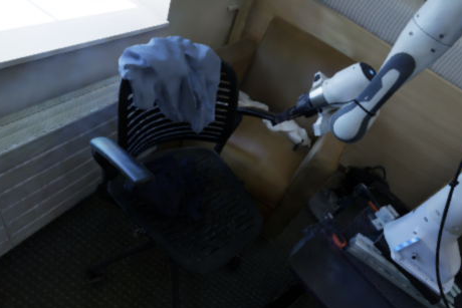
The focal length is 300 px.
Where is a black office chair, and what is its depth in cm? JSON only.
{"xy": [116, 155], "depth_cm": 76.3}
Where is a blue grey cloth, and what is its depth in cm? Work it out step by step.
Location: (176, 88)
Endpoints: (121, 55), (215, 95)
Apparent size = √((215 − 121)² + (95 − 55)²) = 102 px
True size ≈ 31.7 cm
Distance = focal length × true size ÷ apparent size = 300 × 31.7 ÷ 102 = 93.2 cm
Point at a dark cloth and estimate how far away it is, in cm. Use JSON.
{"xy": [175, 187], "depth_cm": 102.3}
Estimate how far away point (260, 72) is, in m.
1.672
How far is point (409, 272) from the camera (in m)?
0.789
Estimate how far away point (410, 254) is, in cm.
79.1
